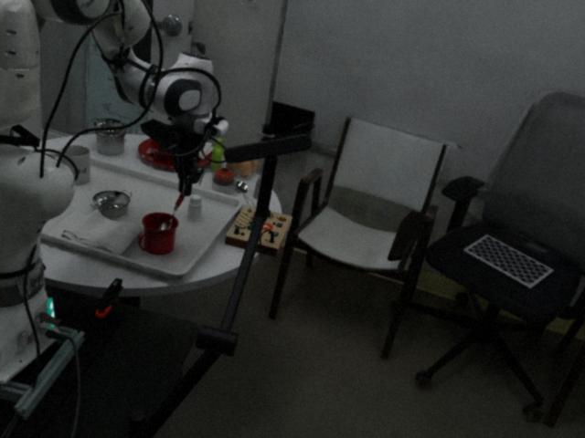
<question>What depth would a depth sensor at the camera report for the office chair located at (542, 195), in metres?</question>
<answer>2.35</answer>
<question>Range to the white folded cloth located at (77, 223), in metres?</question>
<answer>1.53</answer>
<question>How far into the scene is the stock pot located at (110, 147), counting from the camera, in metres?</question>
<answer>1.97</answer>
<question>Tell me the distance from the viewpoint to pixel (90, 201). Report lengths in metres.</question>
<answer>1.71</answer>
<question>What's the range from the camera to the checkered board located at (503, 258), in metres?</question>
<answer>2.27</answer>
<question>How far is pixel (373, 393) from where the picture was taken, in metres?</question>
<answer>2.26</answer>
